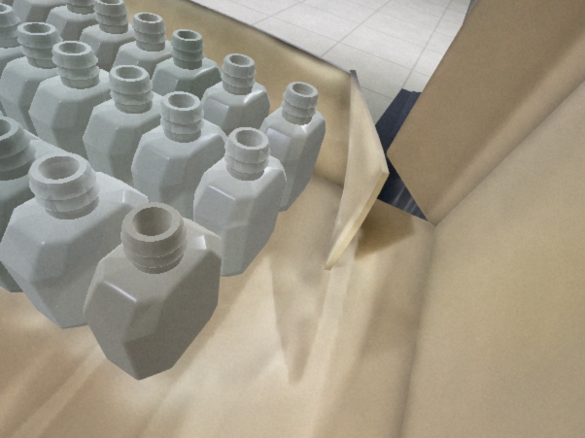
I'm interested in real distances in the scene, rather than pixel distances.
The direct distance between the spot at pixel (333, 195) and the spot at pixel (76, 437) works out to 0.12 m.
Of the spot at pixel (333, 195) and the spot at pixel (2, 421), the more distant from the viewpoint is the spot at pixel (333, 195).
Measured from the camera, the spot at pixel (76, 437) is 0.08 m away.
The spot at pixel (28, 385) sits 0.09 m from the camera.
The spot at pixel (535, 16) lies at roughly 0.10 m from the camera.
